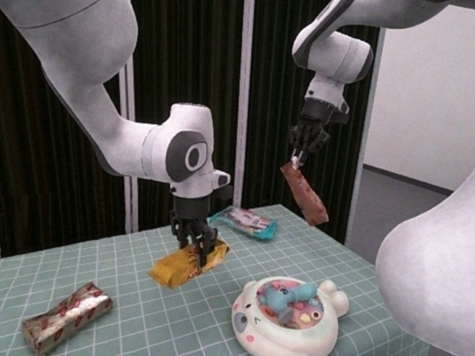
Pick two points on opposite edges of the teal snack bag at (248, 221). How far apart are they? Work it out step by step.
Physical size ≈ 20.8 cm
Endpoints: (216, 213), (274, 229)
Size in pixels = sqrt((274 - 216)^2 + (229 - 213)^2) = 60 px
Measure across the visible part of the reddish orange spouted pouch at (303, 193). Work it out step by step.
Physical size ≈ 18.5 cm
Endpoints: (287, 163), (320, 223)
Size in pixels = sqrt((320 - 287)^2 + (223 - 163)^2) = 68 px
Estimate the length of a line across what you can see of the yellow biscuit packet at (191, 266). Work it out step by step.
Physical size ≈ 6.7 cm
Endpoints: (182, 248), (196, 276)
Size in pixels = sqrt((196 - 182)^2 + (276 - 248)^2) = 31 px
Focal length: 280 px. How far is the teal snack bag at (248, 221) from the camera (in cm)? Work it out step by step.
Distance from the camera = focal length * physical size / size in pixels = 280 * 20.8 / 60 = 97.1 cm
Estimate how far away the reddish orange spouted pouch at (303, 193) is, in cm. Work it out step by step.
Distance from the camera = focal length * physical size / size in pixels = 280 * 18.5 / 68 = 76.2 cm
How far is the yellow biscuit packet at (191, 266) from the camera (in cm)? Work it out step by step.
Distance from the camera = focal length * physical size / size in pixels = 280 * 6.7 / 31 = 60.5 cm
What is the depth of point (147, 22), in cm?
94.8
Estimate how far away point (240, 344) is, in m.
0.541
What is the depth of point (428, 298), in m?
0.201
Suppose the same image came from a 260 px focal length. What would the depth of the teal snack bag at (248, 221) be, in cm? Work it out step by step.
Distance from the camera = focal length * physical size / size in pixels = 260 * 20.8 / 60 = 90.1 cm
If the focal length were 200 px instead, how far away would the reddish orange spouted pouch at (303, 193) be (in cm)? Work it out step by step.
Distance from the camera = focal length * physical size / size in pixels = 200 * 18.5 / 68 = 54.4 cm
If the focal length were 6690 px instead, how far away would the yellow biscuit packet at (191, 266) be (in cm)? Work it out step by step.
Distance from the camera = focal length * physical size / size in pixels = 6690 * 6.7 / 31 = 1445.9 cm
